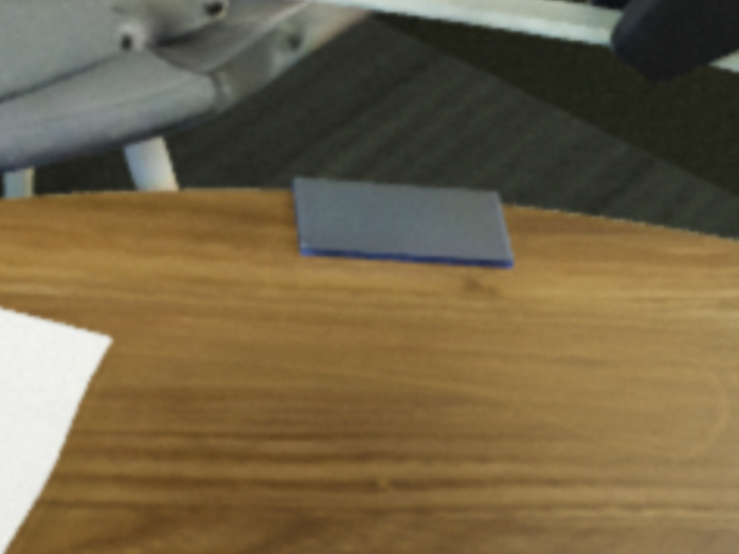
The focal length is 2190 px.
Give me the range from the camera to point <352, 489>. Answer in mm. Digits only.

442

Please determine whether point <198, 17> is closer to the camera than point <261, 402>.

no

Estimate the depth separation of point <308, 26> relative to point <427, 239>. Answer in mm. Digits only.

1113

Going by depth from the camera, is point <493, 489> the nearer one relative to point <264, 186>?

yes

